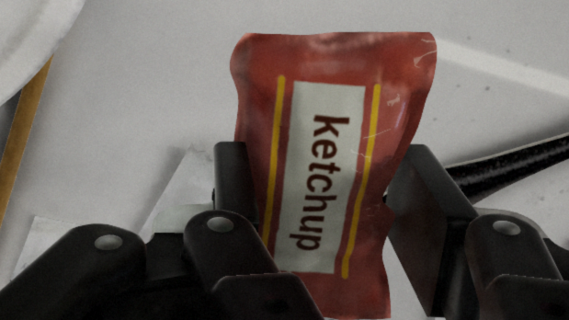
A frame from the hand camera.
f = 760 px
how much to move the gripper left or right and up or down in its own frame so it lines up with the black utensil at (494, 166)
right 8.0 centimetres, down 3.6 centimetres
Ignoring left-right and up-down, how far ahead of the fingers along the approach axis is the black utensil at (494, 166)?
about 8.7 centimetres
